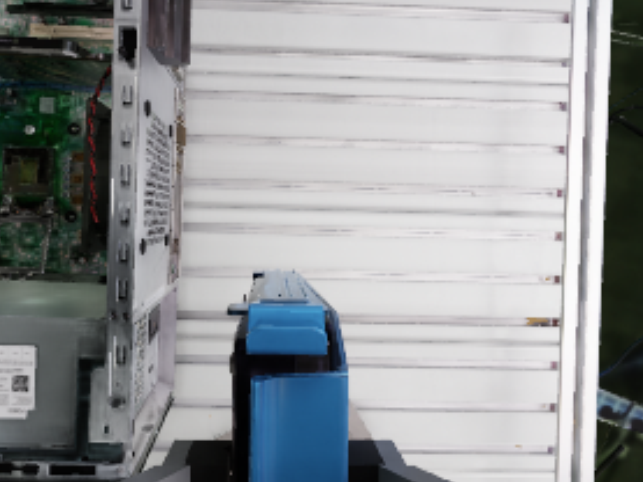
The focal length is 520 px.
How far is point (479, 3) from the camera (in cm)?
47.6
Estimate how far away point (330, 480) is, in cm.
11.0
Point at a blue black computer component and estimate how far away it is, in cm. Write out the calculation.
Location: (279, 309)
Edge pixels: (232, 386), (347, 383)
Size in the image = √((347 - 232)² + (386 - 383)²) = 115 px
Real size ≈ 2.5 cm
Distance from the camera = focal length × real size / size in the image = 520 × 2.5 / 115 = 11.3 cm
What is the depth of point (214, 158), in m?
0.47
